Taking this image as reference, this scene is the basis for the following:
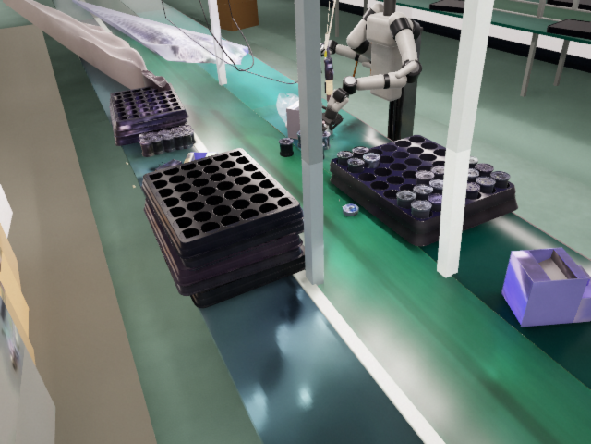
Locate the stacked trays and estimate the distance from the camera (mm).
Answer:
[128, 106], 2790 mm

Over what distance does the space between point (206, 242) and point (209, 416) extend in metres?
0.982

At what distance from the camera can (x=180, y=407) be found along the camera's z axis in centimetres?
217.0

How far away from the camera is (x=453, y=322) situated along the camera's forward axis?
1.494 meters

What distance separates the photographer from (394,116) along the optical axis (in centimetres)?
278.0

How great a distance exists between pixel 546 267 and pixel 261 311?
2.852 feet

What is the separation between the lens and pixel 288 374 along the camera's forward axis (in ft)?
4.457

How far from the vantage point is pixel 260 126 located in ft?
9.264

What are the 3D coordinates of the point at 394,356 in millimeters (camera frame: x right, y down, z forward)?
(278, 376, 1396)

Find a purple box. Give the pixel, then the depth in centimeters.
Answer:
[533,297], 139.8 centimeters

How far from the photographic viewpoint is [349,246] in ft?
6.022

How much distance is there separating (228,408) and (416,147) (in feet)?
4.644

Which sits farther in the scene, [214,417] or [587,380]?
[214,417]

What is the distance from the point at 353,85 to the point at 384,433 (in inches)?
57.29

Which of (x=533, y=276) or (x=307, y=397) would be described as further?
(x=533, y=276)

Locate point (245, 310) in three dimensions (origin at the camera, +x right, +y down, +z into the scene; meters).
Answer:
(-0.159, 0.278, 1.575)

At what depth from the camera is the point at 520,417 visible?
1220 mm

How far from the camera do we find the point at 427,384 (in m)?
1.314

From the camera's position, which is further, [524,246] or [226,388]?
[226,388]
